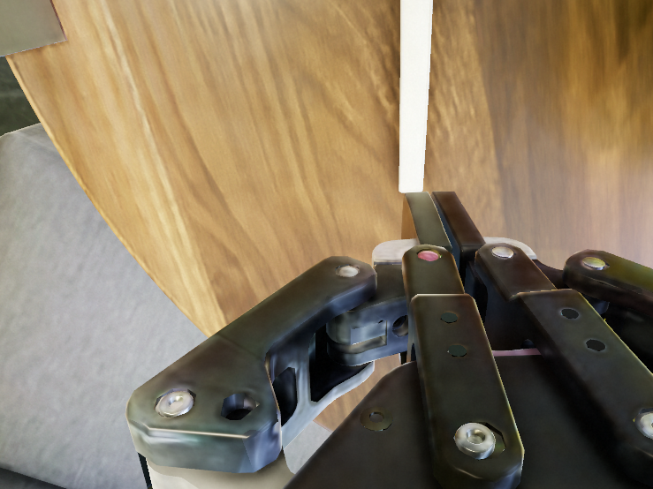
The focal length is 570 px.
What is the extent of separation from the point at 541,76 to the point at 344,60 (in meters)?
0.083

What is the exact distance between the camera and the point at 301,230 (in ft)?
0.852

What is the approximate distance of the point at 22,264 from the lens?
0.996 m

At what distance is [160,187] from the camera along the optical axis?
252 mm

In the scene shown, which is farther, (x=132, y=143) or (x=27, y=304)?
(x=27, y=304)

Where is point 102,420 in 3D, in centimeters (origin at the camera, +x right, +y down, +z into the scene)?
(-41.7, 33.1, 109.5)

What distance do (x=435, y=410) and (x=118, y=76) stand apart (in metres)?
0.205

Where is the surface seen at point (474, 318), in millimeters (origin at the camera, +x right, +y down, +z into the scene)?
(26, 13, 98)

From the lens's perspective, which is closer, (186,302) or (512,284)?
(512,284)

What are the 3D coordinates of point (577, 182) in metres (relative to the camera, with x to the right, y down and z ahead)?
(0.113, -0.028, 0.253)

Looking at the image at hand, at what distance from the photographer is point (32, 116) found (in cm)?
126.0

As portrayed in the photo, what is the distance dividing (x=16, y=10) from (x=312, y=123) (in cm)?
11.9

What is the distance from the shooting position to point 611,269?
11.9 centimetres

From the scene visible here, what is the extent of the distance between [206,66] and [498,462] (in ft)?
0.667

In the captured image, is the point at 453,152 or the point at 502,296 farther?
the point at 453,152

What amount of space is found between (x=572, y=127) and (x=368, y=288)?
0.170 metres

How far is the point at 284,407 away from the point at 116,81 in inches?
6.88

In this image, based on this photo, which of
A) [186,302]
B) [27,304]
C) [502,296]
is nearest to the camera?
[502,296]

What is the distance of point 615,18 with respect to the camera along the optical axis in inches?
8.97

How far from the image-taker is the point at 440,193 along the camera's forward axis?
16.3 cm

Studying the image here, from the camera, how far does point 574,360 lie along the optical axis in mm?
88

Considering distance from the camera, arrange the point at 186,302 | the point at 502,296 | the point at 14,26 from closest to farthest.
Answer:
the point at 502,296
the point at 14,26
the point at 186,302

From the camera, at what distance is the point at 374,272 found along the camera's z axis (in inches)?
4.79
